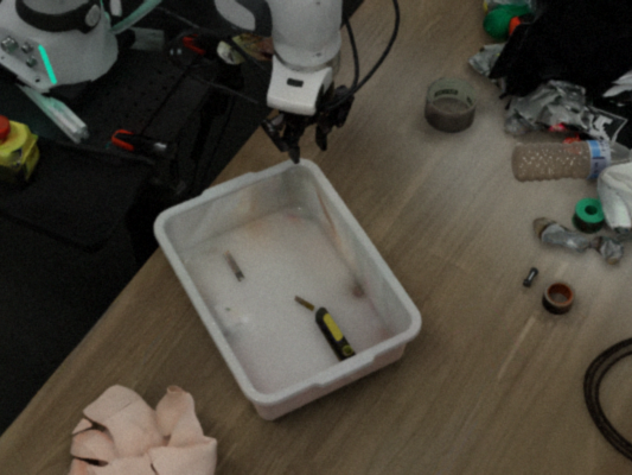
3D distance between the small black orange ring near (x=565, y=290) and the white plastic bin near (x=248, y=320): 0.47 m
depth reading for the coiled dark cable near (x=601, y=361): 1.68 m
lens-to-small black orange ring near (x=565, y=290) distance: 1.75 m
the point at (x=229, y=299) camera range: 1.75 m
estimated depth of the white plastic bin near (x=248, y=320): 1.73 m
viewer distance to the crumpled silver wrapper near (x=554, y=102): 1.92 m
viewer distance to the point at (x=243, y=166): 1.90 m
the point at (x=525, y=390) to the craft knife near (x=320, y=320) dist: 0.31 m
